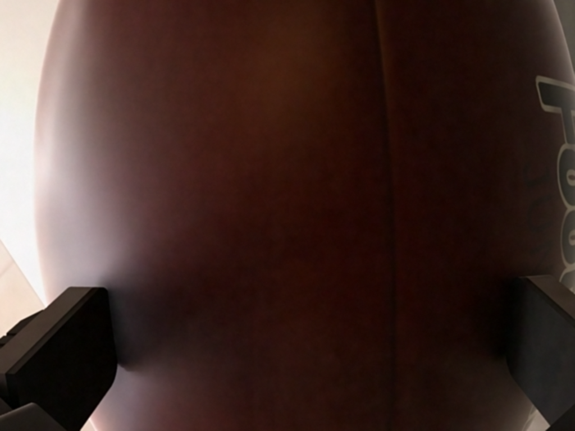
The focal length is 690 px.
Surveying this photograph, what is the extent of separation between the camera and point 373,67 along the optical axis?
123 millimetres

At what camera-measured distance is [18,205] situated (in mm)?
376

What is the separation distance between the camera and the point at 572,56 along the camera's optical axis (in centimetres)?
22.2

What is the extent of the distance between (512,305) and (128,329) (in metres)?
0.08

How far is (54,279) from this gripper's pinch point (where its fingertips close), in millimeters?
58

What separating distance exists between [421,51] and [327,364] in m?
0.06

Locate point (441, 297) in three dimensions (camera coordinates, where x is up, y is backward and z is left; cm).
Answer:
(-1.6, -13.1, -2.9)

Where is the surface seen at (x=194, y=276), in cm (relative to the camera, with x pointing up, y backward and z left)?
(-1.1, -13.0, 1.8)

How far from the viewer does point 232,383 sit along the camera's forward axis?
13.5cm

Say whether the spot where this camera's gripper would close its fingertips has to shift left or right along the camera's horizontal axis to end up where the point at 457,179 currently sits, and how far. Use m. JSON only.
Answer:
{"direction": "right", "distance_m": 0.027}

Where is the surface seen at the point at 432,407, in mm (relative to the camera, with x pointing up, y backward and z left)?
(-39, -139, -29)

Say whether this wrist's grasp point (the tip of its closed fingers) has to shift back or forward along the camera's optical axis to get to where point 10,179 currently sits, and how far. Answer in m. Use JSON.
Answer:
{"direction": "forward", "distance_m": 0.222}

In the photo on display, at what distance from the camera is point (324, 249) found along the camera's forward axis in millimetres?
124

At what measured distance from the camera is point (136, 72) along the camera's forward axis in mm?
130

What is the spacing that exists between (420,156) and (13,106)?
289 mm

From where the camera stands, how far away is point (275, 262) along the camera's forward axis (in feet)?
0.41

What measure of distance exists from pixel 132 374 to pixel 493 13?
10.3 cm

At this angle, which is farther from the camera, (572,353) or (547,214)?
(547,214)

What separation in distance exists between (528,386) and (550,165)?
0.04 m

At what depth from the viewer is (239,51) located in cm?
12.3

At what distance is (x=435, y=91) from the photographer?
0.12m

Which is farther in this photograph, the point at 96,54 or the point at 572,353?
the point at 96,54

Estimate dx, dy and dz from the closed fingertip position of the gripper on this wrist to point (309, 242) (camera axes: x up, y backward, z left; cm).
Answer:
(1.5, 2.7, 0.1)

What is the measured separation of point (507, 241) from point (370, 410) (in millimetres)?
43

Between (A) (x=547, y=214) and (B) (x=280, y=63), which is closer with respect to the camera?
(B) (x=280, y=63)
